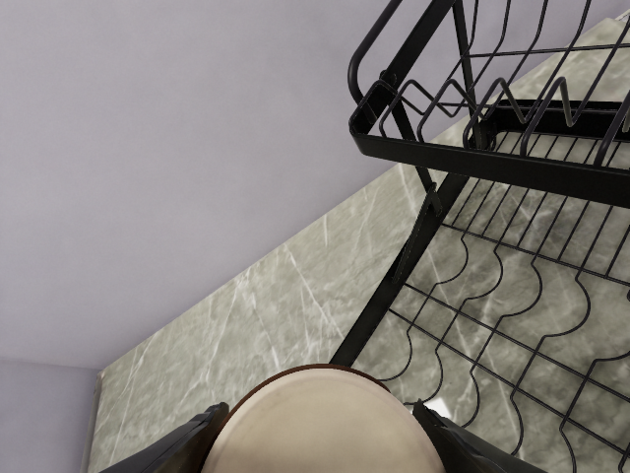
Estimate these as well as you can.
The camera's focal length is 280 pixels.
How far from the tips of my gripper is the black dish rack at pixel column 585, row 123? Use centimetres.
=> 39.6 centimetres
